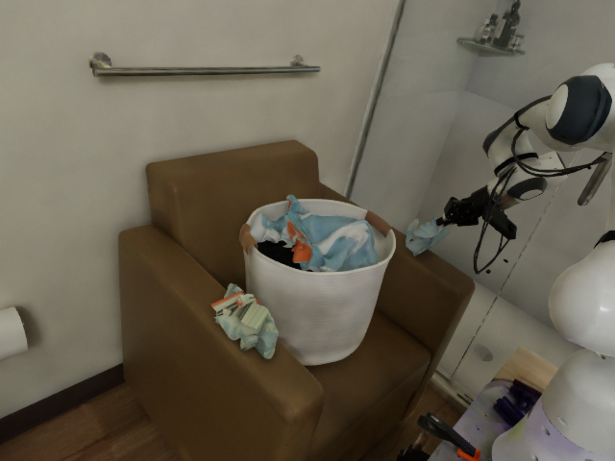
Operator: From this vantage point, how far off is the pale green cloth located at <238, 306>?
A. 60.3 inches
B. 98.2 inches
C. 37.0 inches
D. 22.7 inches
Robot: C. 37.0 inches
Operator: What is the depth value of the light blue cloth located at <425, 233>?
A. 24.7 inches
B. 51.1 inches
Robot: B. 51.1 inches
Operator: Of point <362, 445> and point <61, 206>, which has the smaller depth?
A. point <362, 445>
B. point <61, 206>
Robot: B. point <61, 206>
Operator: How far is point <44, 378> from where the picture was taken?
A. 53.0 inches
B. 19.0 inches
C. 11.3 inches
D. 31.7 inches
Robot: A. 53.0 inches
